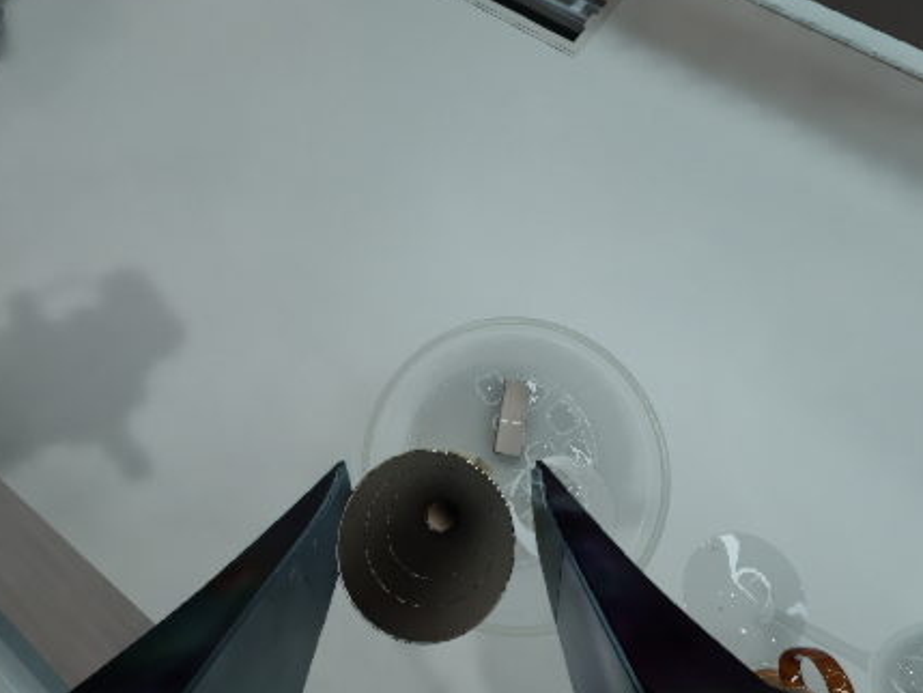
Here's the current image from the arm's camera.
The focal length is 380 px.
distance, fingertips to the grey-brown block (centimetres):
16
